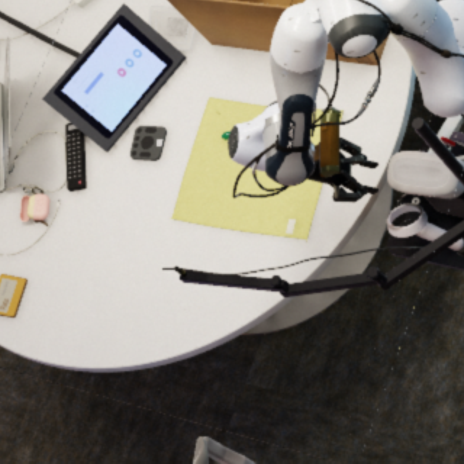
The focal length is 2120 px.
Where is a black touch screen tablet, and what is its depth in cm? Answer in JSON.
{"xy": [128, 42], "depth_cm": 515.4}
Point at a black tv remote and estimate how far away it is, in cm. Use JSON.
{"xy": [77, 183], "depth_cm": 510.0}
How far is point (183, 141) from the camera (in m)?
5.064
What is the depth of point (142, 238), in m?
4.988
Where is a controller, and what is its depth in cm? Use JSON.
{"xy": [408, 225], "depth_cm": 452.5}
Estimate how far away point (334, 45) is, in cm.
401.8
